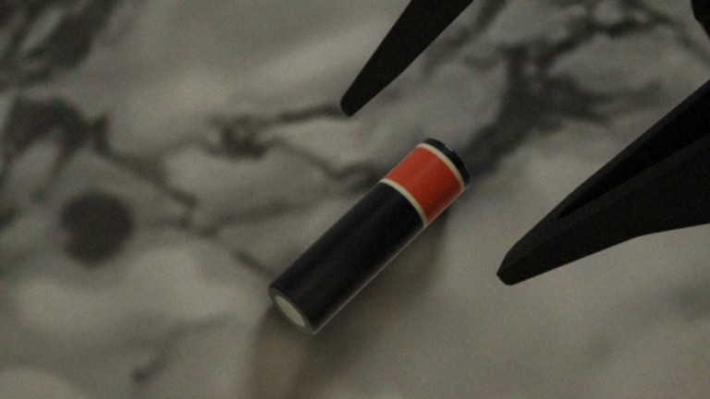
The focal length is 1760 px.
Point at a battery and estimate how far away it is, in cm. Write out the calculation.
Position in the image: (330, 288)
Endpoints: (284, 316), (456, 154)
Size in the image = √((456 - 284)² + (316 - 154)²) = 236 px
Actual size ≈ 5.0 cm
Distance from the camera = focal length × actual size / size in the image = 1760 × 5.0 / 236 = 37.3 cm
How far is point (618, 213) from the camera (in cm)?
31.0
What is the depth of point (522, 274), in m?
0.33
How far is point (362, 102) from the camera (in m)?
0.33
